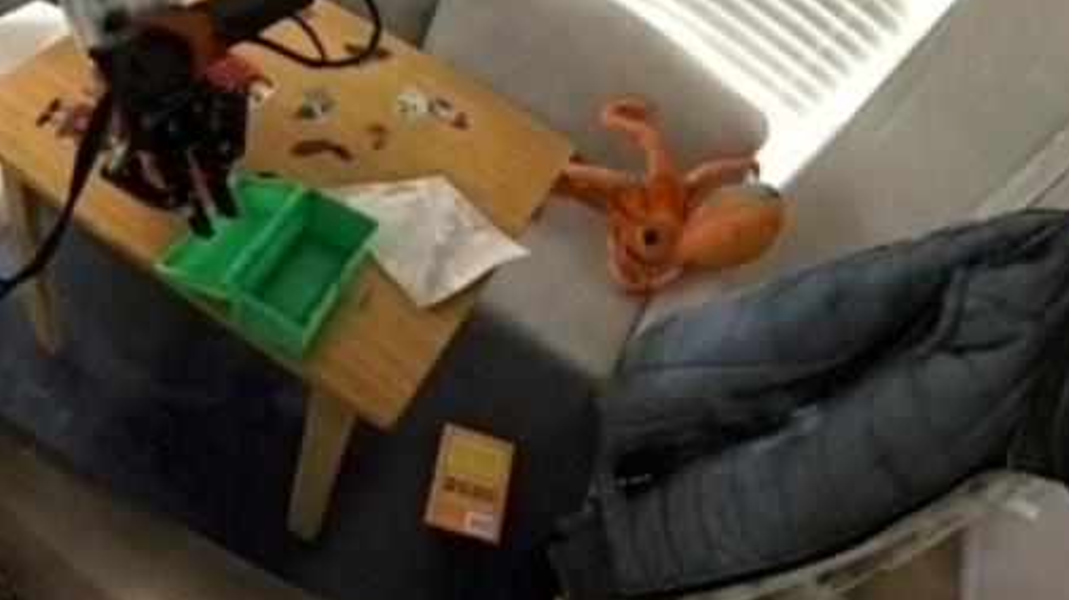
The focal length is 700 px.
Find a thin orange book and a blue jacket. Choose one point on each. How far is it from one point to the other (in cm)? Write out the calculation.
Thin orange book: at (470, 505), depth ≈ 118.0 cm
Blue jacket: at (910, 379), depth ≈ 55.3 cm
Offset in the image plane ≈ 45.6 cm
Depth offset = 118.0 − 55.3 = 62.7 cm
Distance = √(offset in the image plane² + depth offset²) = √(45.6² + 62.7²) = 77.5 cm
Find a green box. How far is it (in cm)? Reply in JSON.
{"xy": [260, 263], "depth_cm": 59.5}
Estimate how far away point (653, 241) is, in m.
1.474
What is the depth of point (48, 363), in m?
1.049
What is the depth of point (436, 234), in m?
0.714
